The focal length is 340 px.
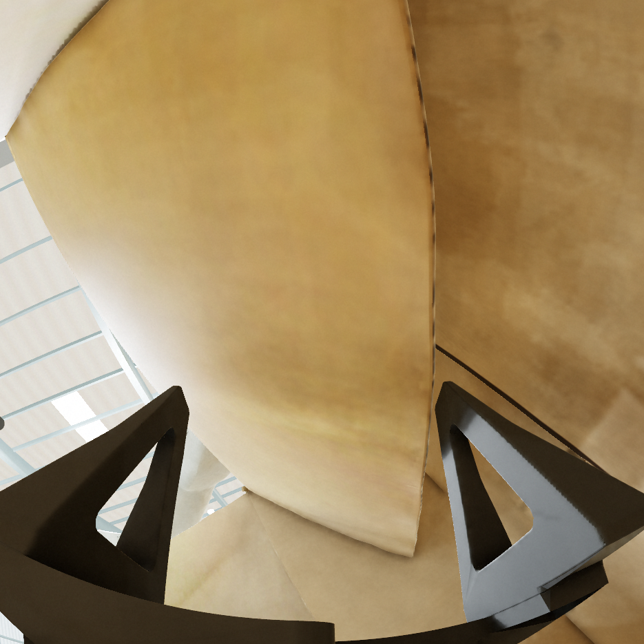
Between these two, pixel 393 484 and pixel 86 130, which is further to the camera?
pixel 393 484

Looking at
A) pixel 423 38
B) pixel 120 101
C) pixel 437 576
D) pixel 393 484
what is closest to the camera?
pixel 120 101

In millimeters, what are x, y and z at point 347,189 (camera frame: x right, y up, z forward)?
(5, 24, 58)

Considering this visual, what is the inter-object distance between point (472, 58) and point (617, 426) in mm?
136

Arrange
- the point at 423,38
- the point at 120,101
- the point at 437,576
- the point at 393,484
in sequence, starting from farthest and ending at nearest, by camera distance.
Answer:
the point at 437,576 → the point at 393,484 → the point at 423,38 → the point at 120,101

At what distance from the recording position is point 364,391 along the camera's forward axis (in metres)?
0.097

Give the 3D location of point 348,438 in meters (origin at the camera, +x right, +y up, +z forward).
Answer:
(0.010, -0.044, 0.122)

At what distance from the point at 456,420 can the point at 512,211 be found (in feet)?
0.232

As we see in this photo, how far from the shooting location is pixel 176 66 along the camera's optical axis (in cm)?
5.1

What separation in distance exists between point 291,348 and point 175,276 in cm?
4.4

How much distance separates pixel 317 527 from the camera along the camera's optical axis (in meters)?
0.282

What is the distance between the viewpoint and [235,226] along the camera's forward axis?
75mm

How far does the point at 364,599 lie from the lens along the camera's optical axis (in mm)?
219

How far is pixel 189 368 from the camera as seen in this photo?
14.8cm

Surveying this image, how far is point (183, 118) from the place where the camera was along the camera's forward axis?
0.060 meters

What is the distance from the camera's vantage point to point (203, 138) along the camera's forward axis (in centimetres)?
6.2

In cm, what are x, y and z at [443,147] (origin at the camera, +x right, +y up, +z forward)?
(4.5, 6.5, 10.8)

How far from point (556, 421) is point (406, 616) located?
221 millimetres

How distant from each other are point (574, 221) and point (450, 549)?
0.284 metres

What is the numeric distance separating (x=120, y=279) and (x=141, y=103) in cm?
8.2

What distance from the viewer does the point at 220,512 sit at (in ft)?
1.025

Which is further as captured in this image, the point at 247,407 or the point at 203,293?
the point at 247,407
